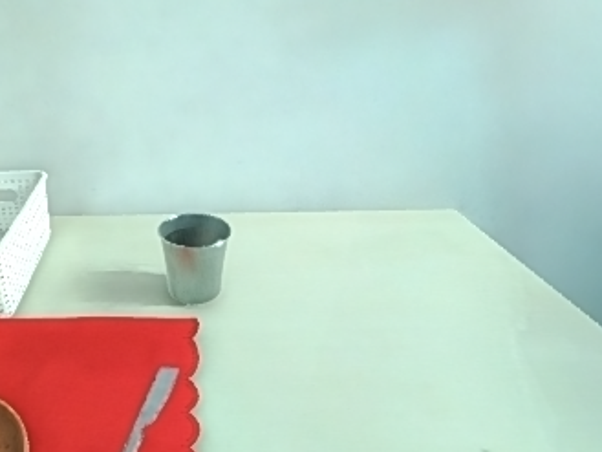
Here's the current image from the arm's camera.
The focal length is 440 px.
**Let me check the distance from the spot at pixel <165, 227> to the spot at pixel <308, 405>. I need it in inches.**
~9.0 in

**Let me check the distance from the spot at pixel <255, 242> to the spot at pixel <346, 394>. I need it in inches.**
~10.4 in

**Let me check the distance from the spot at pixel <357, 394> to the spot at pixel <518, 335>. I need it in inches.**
~7.8 in

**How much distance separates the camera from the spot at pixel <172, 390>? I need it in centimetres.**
~35.1 cm

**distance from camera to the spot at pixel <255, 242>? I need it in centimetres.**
~60.4 cm

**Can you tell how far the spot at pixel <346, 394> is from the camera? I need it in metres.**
~0.392 m

